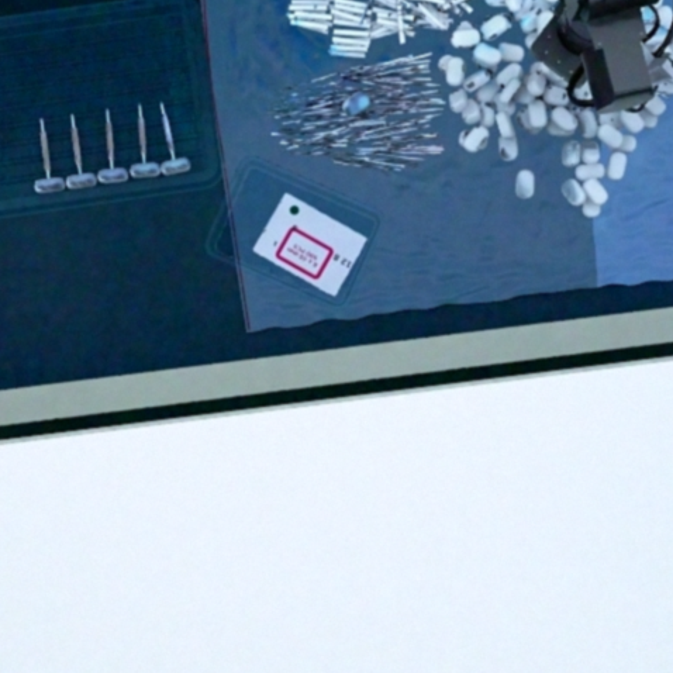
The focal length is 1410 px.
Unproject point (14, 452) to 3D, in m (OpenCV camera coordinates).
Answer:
(-0.258, 0.093, 1.137)

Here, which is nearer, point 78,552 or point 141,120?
point 78,552

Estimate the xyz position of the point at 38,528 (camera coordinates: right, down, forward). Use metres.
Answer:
(-0.238, 0.154, 1.135)

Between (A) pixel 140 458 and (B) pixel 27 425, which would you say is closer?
(A) pixel 140 458

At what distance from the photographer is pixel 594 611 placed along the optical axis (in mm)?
1132

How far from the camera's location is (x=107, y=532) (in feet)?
3.722

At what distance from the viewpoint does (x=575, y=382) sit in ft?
3.742

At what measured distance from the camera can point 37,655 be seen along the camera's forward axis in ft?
3.707

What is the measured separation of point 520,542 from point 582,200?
0.552 m

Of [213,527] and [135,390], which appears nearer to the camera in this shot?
[213,527]

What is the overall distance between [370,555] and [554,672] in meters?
0.175

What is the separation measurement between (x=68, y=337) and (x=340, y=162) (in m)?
0.362

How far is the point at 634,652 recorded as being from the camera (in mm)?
1131

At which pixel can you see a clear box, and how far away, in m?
(248, 180), 1.588 m

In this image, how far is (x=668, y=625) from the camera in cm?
113.2

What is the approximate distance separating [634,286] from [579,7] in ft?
1.406

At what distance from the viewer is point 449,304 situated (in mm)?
1585

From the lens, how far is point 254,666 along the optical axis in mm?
1130
